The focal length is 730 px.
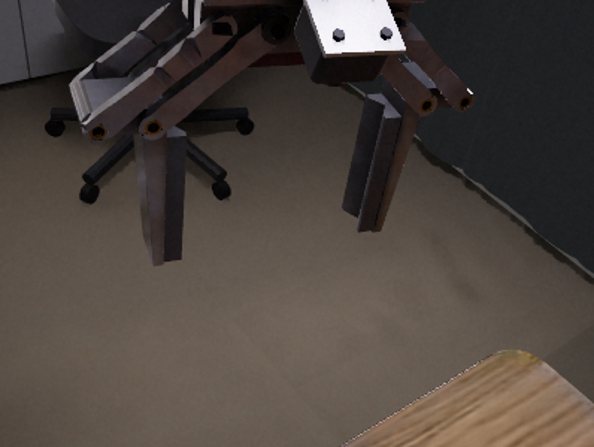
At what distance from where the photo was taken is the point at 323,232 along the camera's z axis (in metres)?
2.05

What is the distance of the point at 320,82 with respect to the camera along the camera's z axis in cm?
22.9

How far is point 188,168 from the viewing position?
2231 millimetres

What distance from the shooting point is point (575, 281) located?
199.3cm

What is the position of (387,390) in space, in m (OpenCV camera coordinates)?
(0.204, 0.377, 1.635)

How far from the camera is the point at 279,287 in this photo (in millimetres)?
1862

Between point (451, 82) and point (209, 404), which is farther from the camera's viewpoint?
point (209, 404)

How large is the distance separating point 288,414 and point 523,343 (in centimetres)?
63.3

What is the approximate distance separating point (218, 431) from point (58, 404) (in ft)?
1.10

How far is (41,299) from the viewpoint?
1752 mm

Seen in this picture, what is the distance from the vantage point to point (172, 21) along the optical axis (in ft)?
0.85

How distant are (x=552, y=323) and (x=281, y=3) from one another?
1781mm

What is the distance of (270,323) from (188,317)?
0.645 ft

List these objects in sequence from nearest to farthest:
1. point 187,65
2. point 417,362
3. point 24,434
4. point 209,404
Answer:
point 187,65 < point 24,434 < point 209,404 < point 417,362

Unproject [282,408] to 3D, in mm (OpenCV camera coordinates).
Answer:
(-30, 399, 1570)

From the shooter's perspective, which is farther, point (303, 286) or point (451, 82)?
point (303, 286)

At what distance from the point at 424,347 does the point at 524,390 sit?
122.2cm

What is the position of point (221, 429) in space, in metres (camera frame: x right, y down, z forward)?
(-0.156, 0.427, 1.515)

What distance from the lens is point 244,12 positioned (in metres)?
0.24

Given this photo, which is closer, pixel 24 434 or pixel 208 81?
pixel 208 81

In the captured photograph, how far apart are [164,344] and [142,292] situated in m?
0.18

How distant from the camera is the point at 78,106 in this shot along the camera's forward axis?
252 millimetres

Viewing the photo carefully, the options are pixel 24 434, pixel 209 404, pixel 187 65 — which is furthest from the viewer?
pixel 209 404
